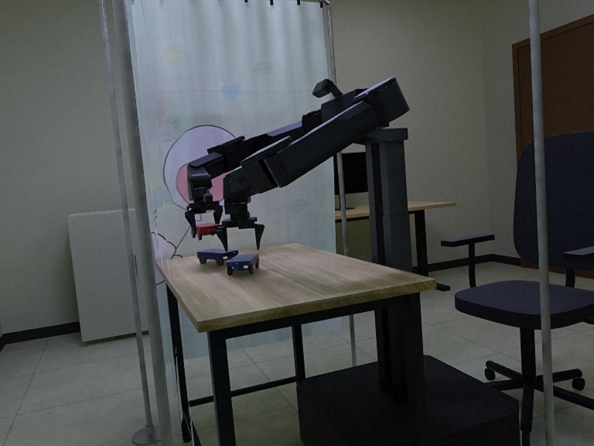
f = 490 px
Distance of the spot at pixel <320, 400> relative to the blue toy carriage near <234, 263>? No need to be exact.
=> 0.6 meters
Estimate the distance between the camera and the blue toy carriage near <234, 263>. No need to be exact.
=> 1.5 meters
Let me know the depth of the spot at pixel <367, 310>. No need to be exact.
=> 1.2 meters
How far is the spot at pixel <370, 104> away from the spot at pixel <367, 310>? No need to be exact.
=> 0.6 meters
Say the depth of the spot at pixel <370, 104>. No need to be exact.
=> 1.4 meters
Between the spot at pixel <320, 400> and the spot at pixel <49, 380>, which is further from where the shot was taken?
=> the spot at pixel <49, 380>
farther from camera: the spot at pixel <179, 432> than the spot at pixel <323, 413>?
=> yes
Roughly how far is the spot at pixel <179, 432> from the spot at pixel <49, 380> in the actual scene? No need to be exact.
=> 1.2 meters
